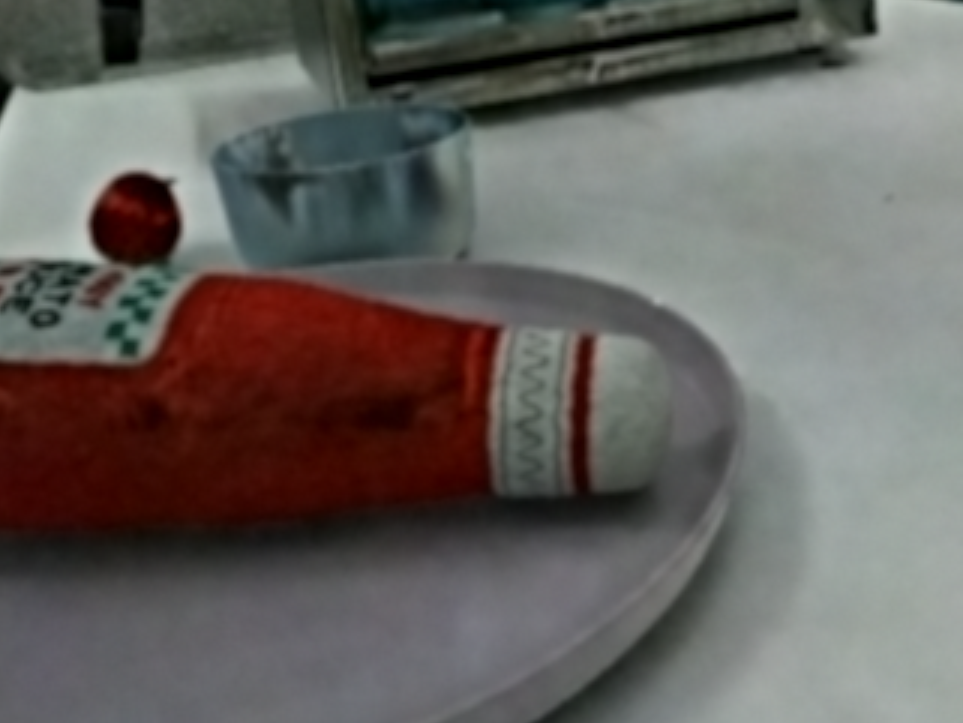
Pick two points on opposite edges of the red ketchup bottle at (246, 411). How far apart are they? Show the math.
True span ≈ 6.3 cm
Edges: (246, 276), (246, 524)
Apparent span = 524 - 276 = 248 px
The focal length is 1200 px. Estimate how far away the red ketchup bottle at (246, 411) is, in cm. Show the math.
Distance from the camera = focal length · true span / apparent span = 1200 · 6.3 / 248 = 30.5 cm
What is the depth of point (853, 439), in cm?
34.7
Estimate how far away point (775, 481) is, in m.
0.329
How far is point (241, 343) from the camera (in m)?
0.298
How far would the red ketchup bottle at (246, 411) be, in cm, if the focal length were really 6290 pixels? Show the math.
Distance from the camera = focal length · true span / apparent span = 6290 · 6.3 / 248 = 159.8 cm
